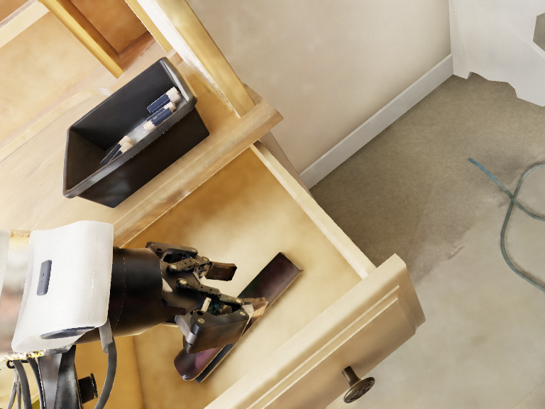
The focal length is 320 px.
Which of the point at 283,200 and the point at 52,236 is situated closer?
the point at 52,236

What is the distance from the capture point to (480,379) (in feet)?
2.38

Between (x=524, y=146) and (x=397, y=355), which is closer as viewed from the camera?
(x=397, y=355)

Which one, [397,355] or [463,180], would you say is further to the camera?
[463,180]

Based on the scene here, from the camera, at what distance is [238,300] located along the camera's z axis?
32.1 cm

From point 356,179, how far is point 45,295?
1.13 meters

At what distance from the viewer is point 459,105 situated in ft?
3.89

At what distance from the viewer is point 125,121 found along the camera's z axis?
473 millimetres

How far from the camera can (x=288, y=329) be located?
373 mm

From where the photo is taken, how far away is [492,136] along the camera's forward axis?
3.444 ft

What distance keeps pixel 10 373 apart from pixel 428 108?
4.579ft

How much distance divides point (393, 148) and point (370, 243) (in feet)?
1.35

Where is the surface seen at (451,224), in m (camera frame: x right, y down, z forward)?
(0.555, 0.063, 0.954)

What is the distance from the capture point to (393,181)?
113.8 centimetres

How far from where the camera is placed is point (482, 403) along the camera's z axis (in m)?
0.70

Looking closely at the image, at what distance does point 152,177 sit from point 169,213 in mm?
236

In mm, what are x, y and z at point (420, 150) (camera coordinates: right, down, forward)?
(552, -200, 1155)
